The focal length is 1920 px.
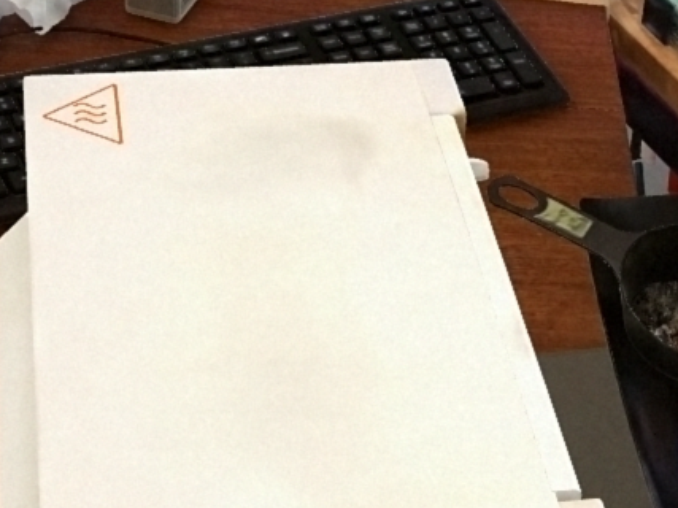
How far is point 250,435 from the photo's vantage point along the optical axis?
0.795 meters

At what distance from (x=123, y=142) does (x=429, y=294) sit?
18.5cm

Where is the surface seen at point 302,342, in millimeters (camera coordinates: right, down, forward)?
(-16, 38, 843)

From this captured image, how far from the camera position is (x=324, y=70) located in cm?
101.6

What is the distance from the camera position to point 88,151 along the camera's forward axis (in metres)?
0.948

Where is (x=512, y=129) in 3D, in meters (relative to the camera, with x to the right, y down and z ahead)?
(0.121, -0.087, 1.333)

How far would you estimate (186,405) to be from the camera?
0.808 metres

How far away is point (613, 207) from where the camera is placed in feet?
3.330

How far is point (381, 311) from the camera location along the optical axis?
86.1cm

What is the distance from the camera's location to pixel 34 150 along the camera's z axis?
94.7 centimetres

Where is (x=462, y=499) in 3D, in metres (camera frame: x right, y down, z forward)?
(0.050, 0.098, 0.771)

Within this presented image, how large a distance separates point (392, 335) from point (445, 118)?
0.573 feet

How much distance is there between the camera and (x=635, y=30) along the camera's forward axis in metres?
1.516

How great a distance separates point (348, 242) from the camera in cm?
90.0
